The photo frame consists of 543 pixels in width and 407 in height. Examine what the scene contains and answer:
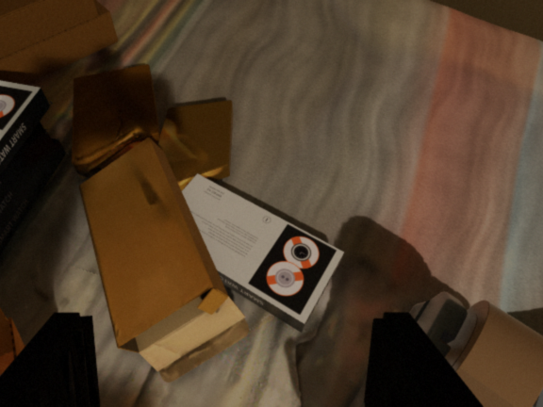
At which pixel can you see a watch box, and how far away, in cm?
(297,268), 43.2 cm

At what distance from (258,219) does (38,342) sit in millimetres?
378

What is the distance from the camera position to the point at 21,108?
16.56 inches

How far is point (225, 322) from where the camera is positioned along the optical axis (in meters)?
0.39

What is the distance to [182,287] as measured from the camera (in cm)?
35.8

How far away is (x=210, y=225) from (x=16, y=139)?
23.2cm

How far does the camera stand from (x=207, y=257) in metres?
0.39

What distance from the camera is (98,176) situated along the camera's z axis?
0.46 metres

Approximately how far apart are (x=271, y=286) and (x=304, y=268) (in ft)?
0.14

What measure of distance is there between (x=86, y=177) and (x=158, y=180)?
0.15 metres

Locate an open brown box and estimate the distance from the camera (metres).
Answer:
[167,293], 0.360 metres

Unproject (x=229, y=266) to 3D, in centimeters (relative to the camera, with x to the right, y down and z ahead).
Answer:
(-4.6, 6.7, 42.8)

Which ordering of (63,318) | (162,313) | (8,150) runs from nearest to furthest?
(63,318)
(162,313)
(8,150)

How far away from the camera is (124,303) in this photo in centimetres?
37.0

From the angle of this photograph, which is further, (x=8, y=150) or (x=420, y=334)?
(x=8, y=150)

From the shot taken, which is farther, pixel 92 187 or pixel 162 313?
pixel 92 187

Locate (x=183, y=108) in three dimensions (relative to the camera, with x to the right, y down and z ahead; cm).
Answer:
(-12.5, -13.3, 55.7)

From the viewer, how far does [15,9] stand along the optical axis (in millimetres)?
528

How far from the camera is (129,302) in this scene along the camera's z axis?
36.9cm
